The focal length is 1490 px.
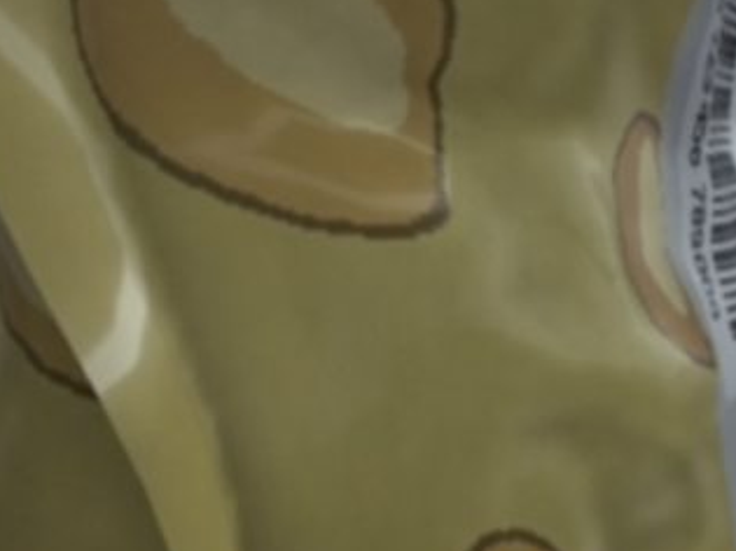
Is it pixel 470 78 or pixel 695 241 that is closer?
pixel 470 78

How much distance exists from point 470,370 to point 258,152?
0.017 metres

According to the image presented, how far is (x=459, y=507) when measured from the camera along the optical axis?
0.078 metres

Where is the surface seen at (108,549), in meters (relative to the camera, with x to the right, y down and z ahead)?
(-0.013, 0.014, 0.075)

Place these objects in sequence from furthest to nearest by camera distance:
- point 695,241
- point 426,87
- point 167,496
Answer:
point 695,241, point 426,87, point 167,496

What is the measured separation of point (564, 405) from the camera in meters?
0.087

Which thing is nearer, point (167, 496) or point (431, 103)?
point (167, 496)

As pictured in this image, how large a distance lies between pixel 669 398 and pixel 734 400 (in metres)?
0.022

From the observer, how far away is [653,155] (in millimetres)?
107

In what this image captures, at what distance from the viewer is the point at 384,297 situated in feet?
0.245

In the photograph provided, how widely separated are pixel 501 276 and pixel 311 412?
0.055 ft

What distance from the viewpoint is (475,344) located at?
0.079 metres

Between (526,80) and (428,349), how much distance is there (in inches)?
0.76

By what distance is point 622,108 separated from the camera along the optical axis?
0.100 m

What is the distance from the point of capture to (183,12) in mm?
69

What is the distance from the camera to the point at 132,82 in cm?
6.8

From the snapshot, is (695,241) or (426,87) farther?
(695,241)

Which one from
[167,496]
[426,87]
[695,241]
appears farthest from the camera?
[695,241]

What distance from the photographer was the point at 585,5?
8.8 centimetres

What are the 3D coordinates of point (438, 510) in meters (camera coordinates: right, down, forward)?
(0.004, 0.012, 0.077)

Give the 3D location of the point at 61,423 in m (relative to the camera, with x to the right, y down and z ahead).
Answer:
(-0.015, 0.008, 0.078)

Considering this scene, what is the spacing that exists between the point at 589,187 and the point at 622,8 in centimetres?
1.3
